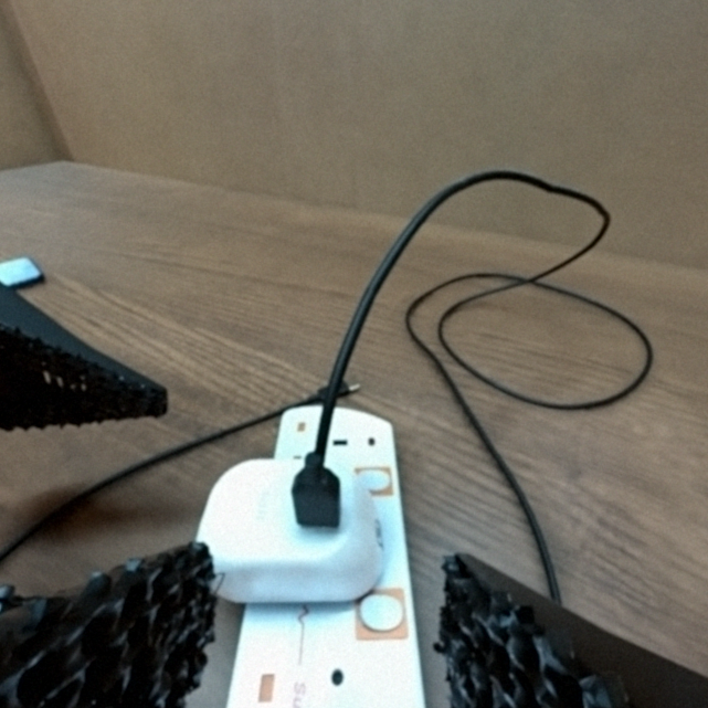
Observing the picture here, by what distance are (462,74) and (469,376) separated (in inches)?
15.47

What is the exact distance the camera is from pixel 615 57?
0.352 metres

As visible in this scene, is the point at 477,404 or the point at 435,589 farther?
the point at 477,404

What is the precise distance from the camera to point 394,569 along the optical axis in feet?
0.481

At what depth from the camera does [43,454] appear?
8.89 inches

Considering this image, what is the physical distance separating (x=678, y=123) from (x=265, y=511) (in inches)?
20.57

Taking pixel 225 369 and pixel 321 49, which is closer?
pixel 225 369

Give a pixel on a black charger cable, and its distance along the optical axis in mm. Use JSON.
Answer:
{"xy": [477, 179], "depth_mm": 137}

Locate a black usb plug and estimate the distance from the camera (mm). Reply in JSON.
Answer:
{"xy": [312, 506], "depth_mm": 116}

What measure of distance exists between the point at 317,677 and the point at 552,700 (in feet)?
0.403

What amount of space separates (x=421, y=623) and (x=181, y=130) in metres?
0.843

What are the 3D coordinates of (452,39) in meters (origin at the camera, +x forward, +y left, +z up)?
(0.411, -0.120, 0.375)

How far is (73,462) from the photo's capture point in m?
0.221

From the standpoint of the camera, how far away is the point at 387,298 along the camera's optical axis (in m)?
0.365

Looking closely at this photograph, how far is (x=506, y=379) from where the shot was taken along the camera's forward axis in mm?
269

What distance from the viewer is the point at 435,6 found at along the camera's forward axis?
1.321 feet

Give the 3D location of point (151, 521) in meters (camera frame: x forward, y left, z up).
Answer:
(0.192, 0.103, -0.086)

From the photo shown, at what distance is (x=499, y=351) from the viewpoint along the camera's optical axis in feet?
0.968

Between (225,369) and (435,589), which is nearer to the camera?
(435,589)
